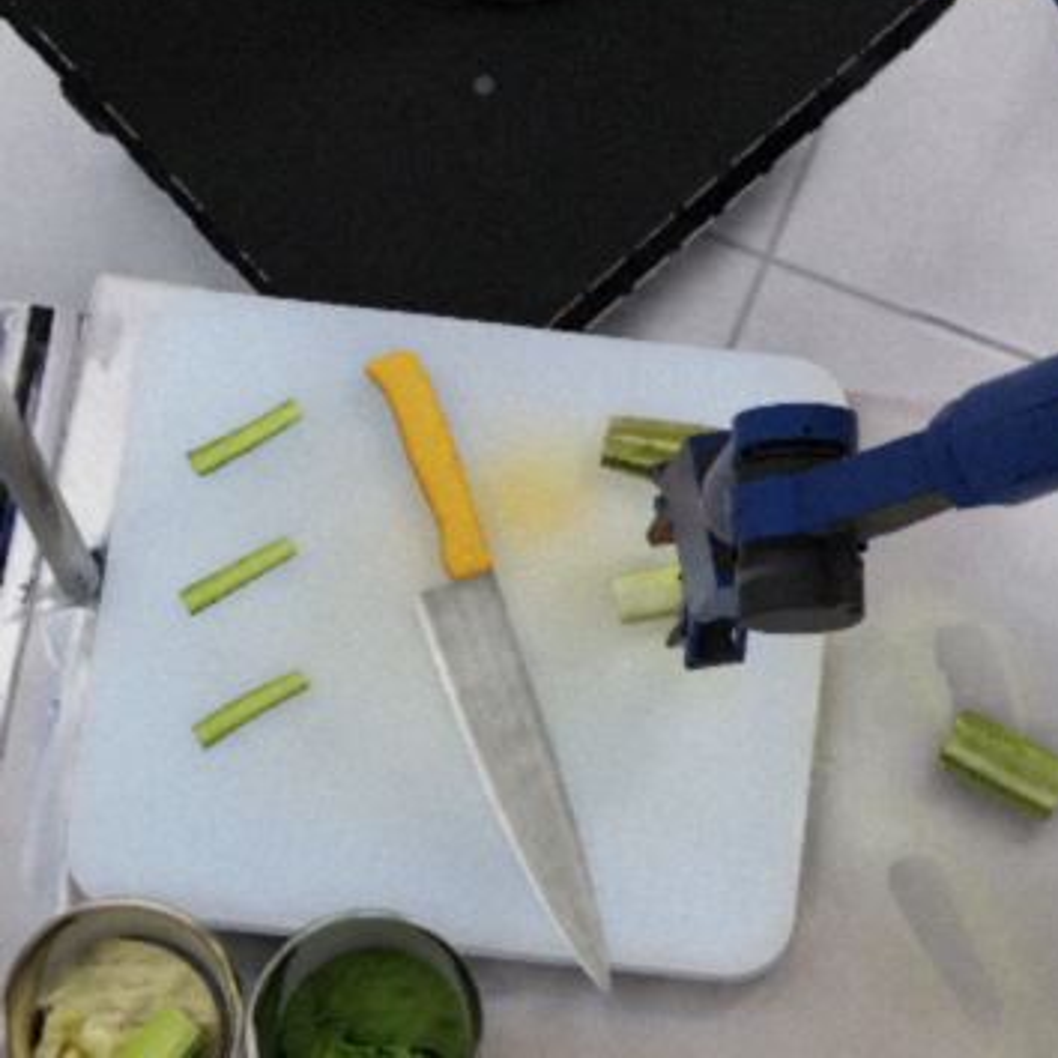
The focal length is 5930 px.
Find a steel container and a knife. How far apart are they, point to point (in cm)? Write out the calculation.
Steel container: at (141, 925), depth: about 317.1 cm
Knife: at (461, 605), depth: about 321.9 cm
Difference across the image: about 23.7 cm
Depth difference = 321.9 - 317.1 = 4.8 cm
Straight-line distance = sqrt(difference across the image^2 + depth difference^2) = sqrt(23.7^2 + 4.8^2) = 24.2 cm
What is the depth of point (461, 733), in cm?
321.3
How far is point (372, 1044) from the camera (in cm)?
318.1
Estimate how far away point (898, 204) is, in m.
4.20
